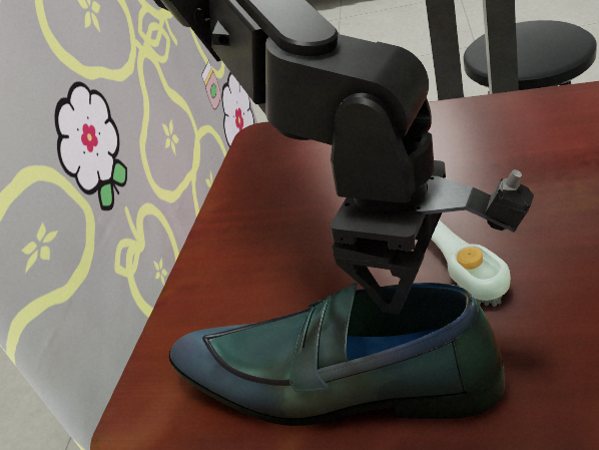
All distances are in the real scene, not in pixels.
Going straight from pixel <276, 364> to pixel <147, 443> covers 148 mm.
In this image, the depth of the dark green leather loafer at pixel <327, 374> is roughly 534 mm.
Between pixel <190, 234> and the dark green leather loafer at pixel <327, 374>, the distance is 374 mm.
